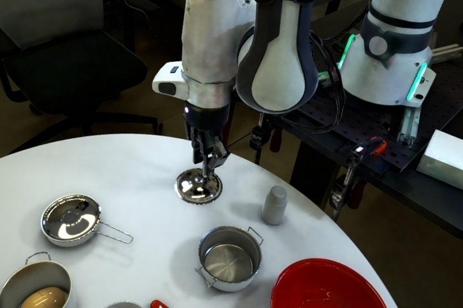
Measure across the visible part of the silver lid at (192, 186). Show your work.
Actual span ≈ 9.5 cm
Edges: (174, 186), (222, 186)
Span in the image = 222 − 174 = 48 px
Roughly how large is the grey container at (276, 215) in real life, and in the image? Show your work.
Actual span ≈ 7.8 cm
Edges: (269, 225), (282, 186)
Span in the image = √((282 − 269)² + (225 − 186)²) = 41 px
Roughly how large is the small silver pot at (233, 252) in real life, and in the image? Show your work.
Actual span ≈ 10.2 cm
Edges: (226, 291), (230, 225)
Span in the image = √((230 − 226)² + (291 − 225)²) = 66 px
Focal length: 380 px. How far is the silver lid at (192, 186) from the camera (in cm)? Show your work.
Depth = focal length × actual span ÷ span in the image = 380 × 9.5 ÷ 48 = 75.2 cm
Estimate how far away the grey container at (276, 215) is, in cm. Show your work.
Depth = focal length × actual span ÷ span in the image = 380 × 7.8 ÷ 41 = 72.3 cm
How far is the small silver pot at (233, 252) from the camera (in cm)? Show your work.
Depth = focal length × actual span ÷ span in the image = 380 × 10.2 ÷ 66 = 58.7 cm
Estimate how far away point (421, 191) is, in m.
0.63
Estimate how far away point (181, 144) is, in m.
0.86
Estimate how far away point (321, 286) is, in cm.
59.3
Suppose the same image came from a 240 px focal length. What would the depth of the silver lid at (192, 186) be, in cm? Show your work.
Depth = focal length × actual span ÷ span in the image = 240 × 9.5 ÷ 48 = 47.5 cm
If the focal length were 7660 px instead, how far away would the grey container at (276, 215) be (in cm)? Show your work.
Depth = focal length × actual span ÷ span in the image = 7660 × 7.8 ÷ 41 = 1457.3 cm
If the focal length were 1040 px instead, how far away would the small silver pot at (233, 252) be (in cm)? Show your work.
Depth = focal length × actual span ÷ span in the image = 1040 × 10.2 ÷ 66 = 160.7 cm
